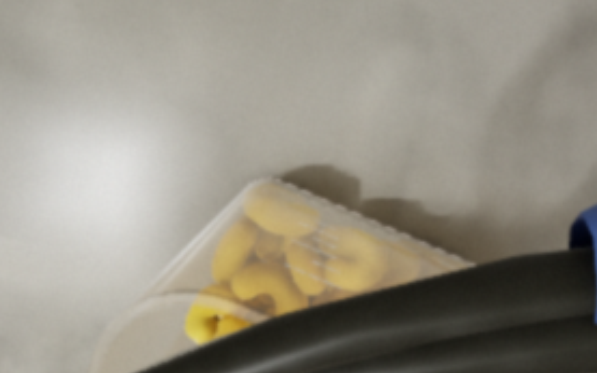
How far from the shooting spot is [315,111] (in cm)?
23.7

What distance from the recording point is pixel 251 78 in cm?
23.6

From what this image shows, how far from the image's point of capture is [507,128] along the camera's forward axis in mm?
232

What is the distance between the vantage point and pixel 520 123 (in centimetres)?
23.1

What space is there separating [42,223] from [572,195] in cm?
26.3

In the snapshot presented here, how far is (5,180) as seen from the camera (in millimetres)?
255

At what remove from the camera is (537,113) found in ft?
0.754

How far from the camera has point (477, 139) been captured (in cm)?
23.4

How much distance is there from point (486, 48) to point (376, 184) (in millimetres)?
73

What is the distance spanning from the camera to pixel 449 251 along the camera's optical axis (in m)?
0.245

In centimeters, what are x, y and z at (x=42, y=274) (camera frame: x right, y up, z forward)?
(-14.1, -5.0, 26.5)

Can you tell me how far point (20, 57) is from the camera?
242 millimetres

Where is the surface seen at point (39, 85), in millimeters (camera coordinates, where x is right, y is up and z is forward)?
(-123, 45, 244)

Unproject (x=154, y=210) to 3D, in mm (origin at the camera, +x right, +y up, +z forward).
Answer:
(-74, -14, 252)
